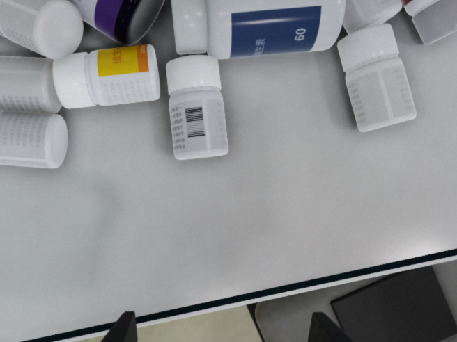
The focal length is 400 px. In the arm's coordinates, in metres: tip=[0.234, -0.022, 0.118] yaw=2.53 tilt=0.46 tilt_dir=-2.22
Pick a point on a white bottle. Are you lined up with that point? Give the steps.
White bottle: at (200, 119)
Where the gripper would land: (207, 245)
Error right in the image ≈ -0.004 m
Error up in the image ≈ 0.073 m
Image right, in the arm's axes = (cos(yaw), sin(yaw)) = (cos(2.53), sin(2.53)) = (-0.819, 0.574)
Image up, in the arm's axes = (-sin(yaw), cos(yaw)) = (-0.574, -0.819)
Move = error right · image right + error up · image up = -0.004 · (-0.819, 0.574) + 0.073 · (-0.574, -0.819) = (-0.039, -0.062) m
New position = tip + move = (0.234, -0.022) + (-0.039, -0.062) = (0.195, -0.084) m
Length of the move = √((-0.039)² + (-0.062)²) = 0.073 m
Lined up (within 0.02 m)? 0.073 ≥ 0.02, so no
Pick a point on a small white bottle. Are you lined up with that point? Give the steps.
Small white bottle: at (45, 27)
Where the gripper would land: (207, 245)
Error right in the image ≈ -0.080 m
Error up in the image ≈ 0.115 m
Image right, in the arm's axes = (cos(yaw), sin(yaw)) = (cos(2.53), sin(2.53)) = (-0.819, 0.574)
Image up, in the arm's axes = (-sin(yaw), cos(yaw)) = (-0.574, -0.819)
Move = error right · image right + error up · image up = -0.080 · (-0.819, 0.574) + 0.115 · (-0.574, -0.819) = (0.000, -0.140) m
New position = tip + move = (0.234, -0.022) + (0.000, -0.140) = (0.234, -0.162) m
Length of the move = √(0.000² + (-0.140)²) = 0.140 m
Lined up (within 0.02 m)? 0.140 ≥ 0.02, so no
